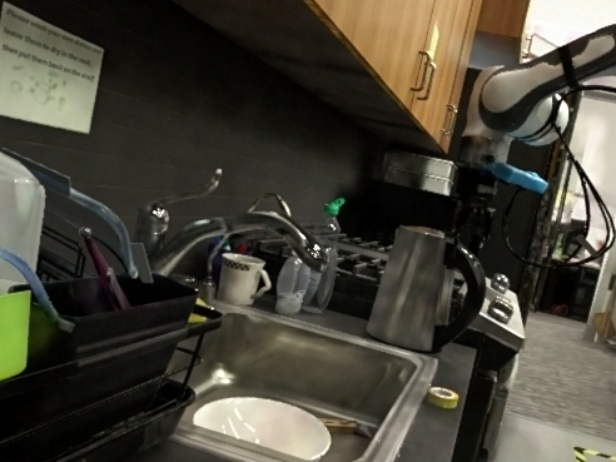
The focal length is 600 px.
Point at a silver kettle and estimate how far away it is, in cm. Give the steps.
Pixel: (418, 288)
Edge pixels: (381, 278), (481, 308)
Apparent span = √((481 − 381)² + (308 − 278)²) = 104 px
True span ≈ 19.7 cm
Distance from the camera = focal length × true span ÷ apparent span = 600 × 19.7 ÷ 104 = 113.7 cm
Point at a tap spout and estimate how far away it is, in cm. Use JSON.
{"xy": [173, 254], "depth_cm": 84.1}
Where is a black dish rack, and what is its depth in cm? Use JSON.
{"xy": [85, 460], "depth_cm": 43.2}
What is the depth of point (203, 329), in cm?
52.6
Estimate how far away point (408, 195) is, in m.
2.11
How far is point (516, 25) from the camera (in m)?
2.59
